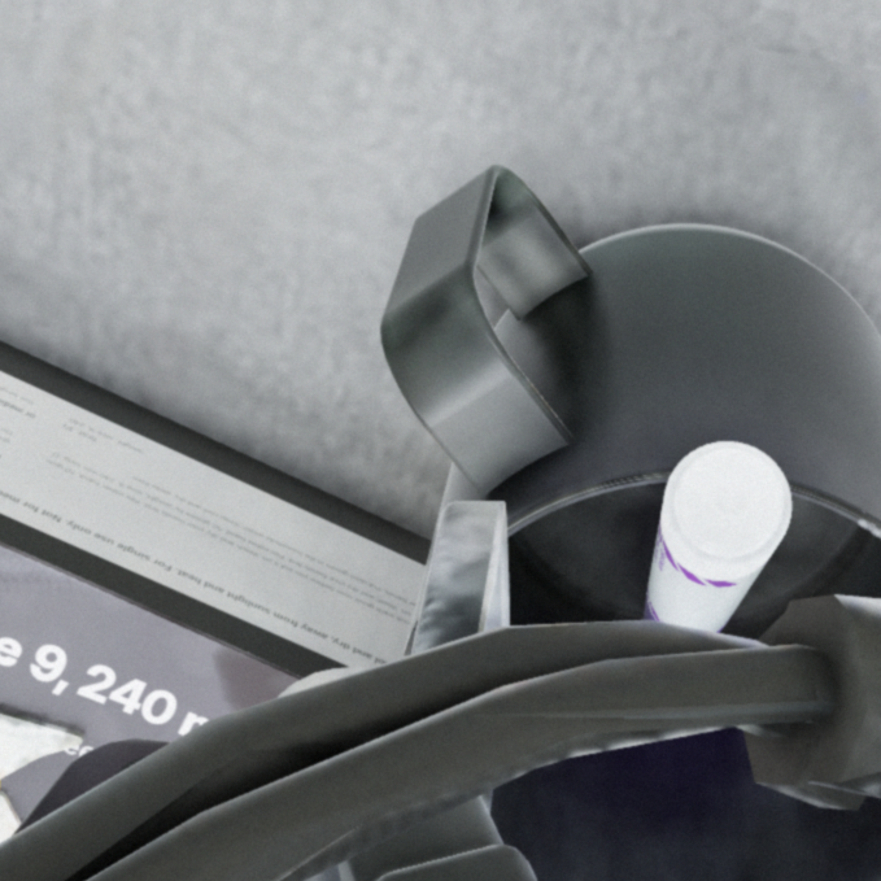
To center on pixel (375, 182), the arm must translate left.
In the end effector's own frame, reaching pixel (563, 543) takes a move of 0.026 metres to the left, 0.063 metres down and 0.108 metres forward.
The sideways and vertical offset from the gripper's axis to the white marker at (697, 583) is 0.004 metres to the left and 0.009 metres down.
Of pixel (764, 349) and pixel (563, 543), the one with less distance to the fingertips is pixel (764, 349).
